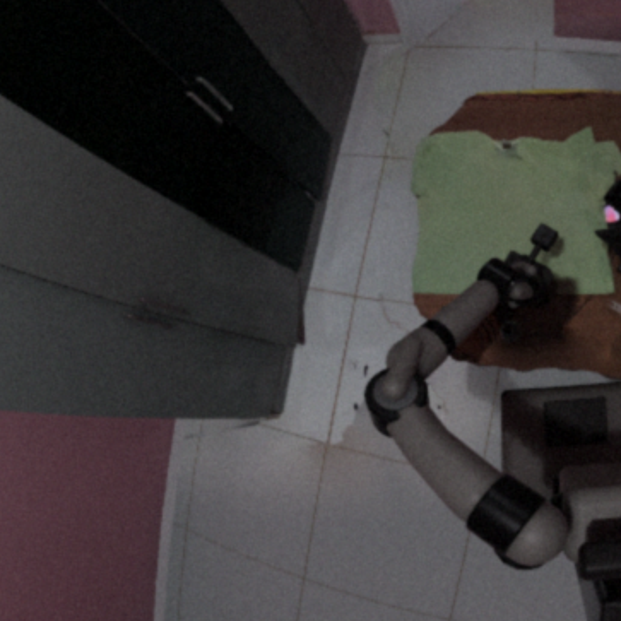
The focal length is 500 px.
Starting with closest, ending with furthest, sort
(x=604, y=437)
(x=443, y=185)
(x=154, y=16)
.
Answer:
(x=154, y=16)
(x=443, y=185)
(x=604, y=437)

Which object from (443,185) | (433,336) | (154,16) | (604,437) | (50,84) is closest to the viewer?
(433,336)

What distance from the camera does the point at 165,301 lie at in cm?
126.2

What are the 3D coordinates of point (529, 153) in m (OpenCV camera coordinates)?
(0.544, -0.390, 1.110)

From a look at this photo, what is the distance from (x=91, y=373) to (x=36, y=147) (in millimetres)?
517

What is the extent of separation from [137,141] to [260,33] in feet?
2.02

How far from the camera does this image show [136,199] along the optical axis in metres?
1.14

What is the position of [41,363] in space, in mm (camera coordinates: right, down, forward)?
(-582, 131, 974)

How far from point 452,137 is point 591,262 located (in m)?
0.49

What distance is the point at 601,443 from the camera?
1.33 meters

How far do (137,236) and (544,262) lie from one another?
3.190 ft

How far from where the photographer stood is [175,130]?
120.1cm

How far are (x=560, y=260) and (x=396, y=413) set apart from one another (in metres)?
0.66

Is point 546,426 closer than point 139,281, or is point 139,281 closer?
point 139,281

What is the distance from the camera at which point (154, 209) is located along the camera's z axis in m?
1.20

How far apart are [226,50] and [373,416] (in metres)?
1.12

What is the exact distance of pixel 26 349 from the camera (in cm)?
93.4

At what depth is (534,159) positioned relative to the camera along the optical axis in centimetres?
110.2

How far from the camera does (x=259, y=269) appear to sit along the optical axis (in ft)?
5.50

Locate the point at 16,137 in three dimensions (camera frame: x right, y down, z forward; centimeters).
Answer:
(-58.3, -29.5, 80.8)

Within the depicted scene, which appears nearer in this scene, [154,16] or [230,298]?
[154,16]

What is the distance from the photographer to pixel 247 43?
53.54 inches

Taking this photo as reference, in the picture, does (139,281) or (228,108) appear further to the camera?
(228,108)
